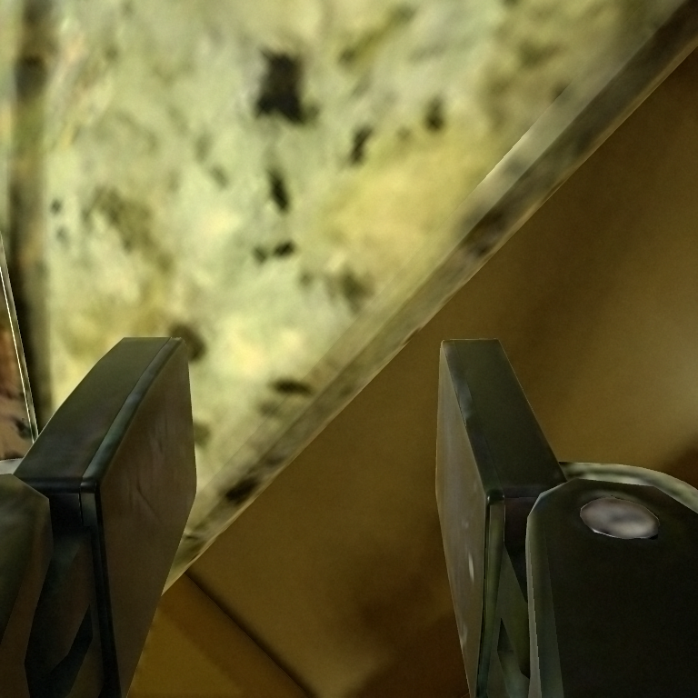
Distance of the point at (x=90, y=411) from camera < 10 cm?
yes

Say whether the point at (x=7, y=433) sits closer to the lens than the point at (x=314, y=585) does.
yes

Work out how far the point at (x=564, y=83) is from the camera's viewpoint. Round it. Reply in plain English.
In camera coordinates, the point at (x=564, y=83) has a depth of 13 cm.

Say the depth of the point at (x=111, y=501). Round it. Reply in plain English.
From the lens, the point at (x=111, y=501) is about 6 cm away.

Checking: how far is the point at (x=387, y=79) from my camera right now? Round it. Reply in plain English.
In camera coordinates, the point at (x=387, y=79) has a depth of 14 cm.

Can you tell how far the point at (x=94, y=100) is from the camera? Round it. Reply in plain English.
The range from the camera to the point at (x=94, y=100) is 16 cm.

